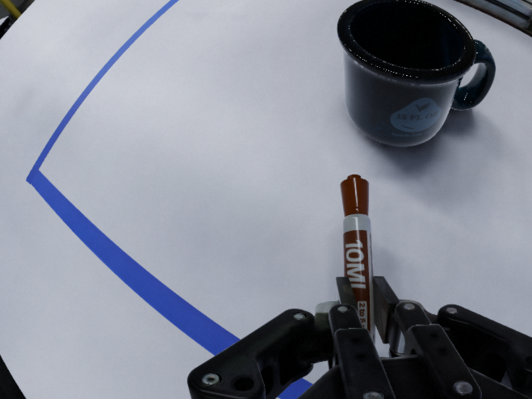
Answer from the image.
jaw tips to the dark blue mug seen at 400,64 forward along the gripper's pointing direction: 0.13 m
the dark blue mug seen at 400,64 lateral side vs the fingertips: Right
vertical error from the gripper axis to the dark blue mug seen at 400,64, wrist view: 0.17 m up
